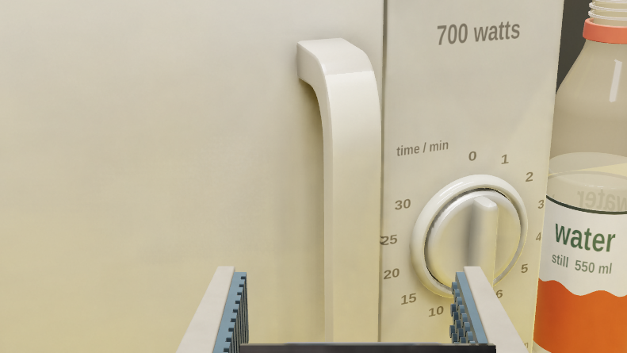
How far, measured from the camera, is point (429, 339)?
13.77 inches

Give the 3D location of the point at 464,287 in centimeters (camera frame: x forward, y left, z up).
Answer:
(19.7, -3.6, -2.6)

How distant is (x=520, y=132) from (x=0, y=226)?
19.6 centimetres

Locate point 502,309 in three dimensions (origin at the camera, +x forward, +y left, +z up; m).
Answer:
(0.185, -0.042, -0.030)

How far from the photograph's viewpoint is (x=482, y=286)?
195 millimetres

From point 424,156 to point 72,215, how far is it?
13.1 centimetres

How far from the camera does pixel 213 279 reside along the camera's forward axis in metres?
0.201

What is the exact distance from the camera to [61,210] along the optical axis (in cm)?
27.6

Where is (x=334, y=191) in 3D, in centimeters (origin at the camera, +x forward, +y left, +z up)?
(27.3, -0.7, -0.5)

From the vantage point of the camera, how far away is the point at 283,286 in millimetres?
316

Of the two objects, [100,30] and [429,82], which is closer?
[100,30]

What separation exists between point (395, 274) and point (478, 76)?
0.084 m

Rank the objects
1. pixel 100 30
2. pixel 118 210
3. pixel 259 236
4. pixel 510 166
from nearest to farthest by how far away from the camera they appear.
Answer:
pixel 100 30
pixel 118 210
pixel 259 236
pixel 510 166

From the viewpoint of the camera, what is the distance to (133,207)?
0.934ft

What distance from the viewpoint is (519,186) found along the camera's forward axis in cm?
34.1

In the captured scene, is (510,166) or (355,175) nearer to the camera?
(355,175)

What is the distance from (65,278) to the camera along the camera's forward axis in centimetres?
28.4

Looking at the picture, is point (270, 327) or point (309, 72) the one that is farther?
point (270, 327)

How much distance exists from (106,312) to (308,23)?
12.2 cm

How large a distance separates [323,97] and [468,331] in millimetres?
110

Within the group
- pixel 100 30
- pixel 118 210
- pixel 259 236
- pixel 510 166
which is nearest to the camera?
pixel 100 30

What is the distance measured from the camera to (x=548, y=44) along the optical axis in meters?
0.323

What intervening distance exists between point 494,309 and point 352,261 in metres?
0.102
